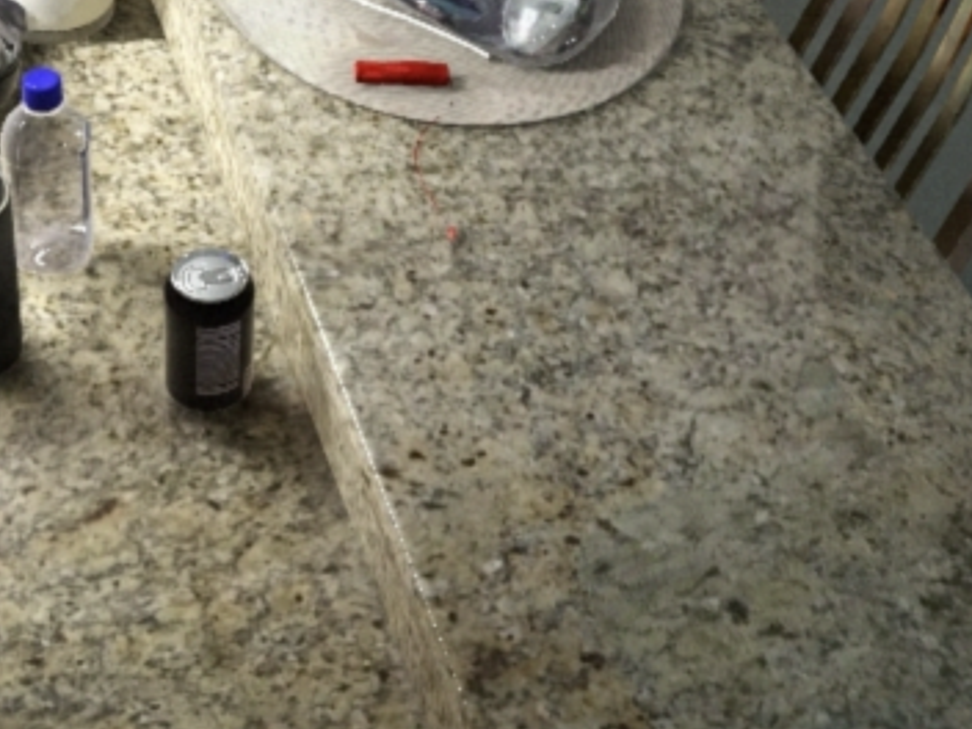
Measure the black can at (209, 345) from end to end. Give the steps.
Real span ≈ 12.5 cm
Endpoints: (209, 248), (209, 411)
Apparent span = 411 − 248 = 163 px
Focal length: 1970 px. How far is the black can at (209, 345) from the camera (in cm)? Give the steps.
Distance from the camera = focal length × real span / apparent span = 1970 × 12.5 / 163 = 151.1 cm
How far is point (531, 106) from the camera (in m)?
1.613
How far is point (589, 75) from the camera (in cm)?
165.3
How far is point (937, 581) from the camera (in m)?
1.314
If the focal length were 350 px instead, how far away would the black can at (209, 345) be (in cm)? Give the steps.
Distance from the camera = focal length × real span / apparent span = 350 × 12.5 / 163 = 26.8 cm
